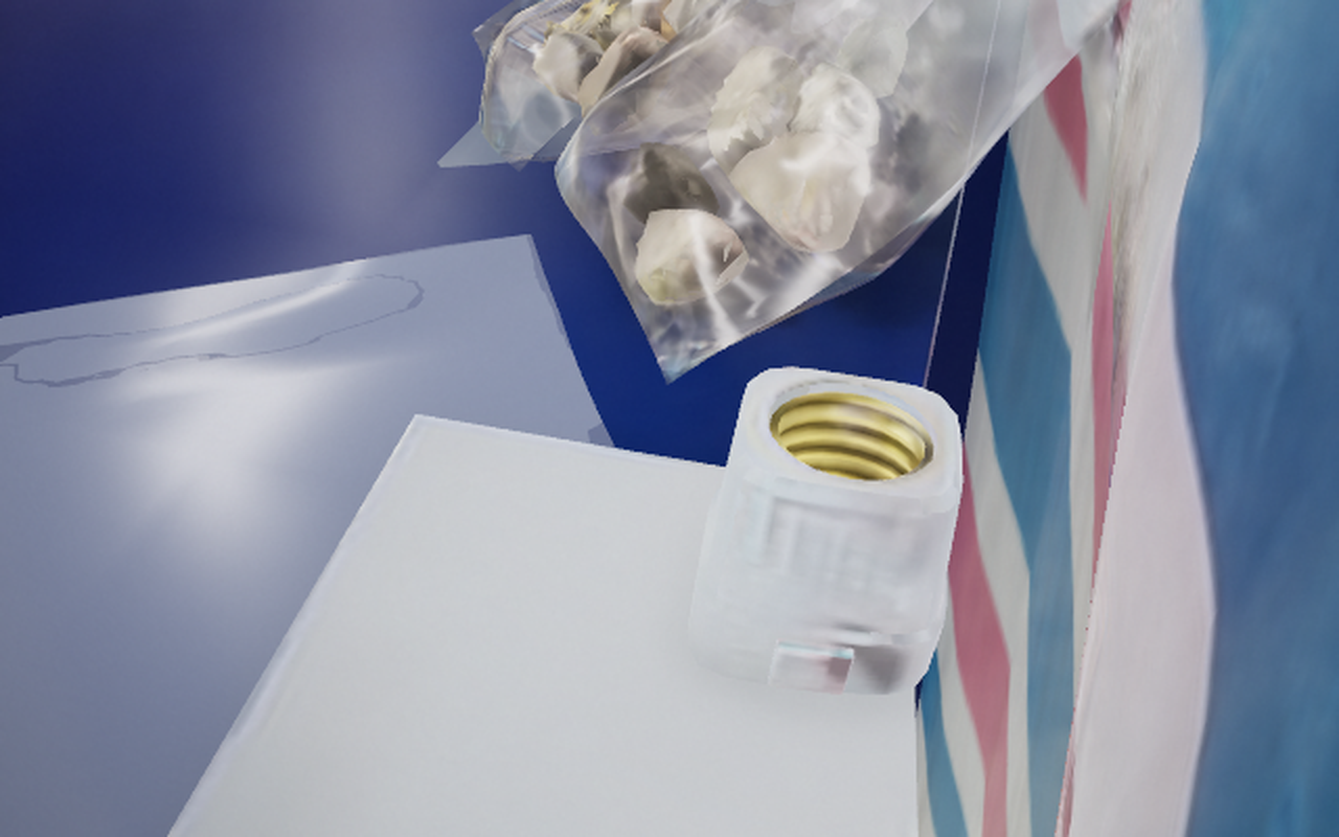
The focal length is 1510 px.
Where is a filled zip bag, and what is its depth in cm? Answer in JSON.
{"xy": [739, 212], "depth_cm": 33.9}
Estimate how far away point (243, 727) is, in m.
0.246
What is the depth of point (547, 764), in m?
0.244
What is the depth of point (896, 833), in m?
0.236
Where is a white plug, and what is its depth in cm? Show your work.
Location: (854, 471)
Edge pixels: (804, 690), (857, 376)
Span in the image = √((857 - 804)² + (690 - 376)²) = 318 px
Actual span ≈ 5.5 cm
Depth = focal length × actual span / span in the image = 1510 × 5.5 / 318 = 26.1 cm
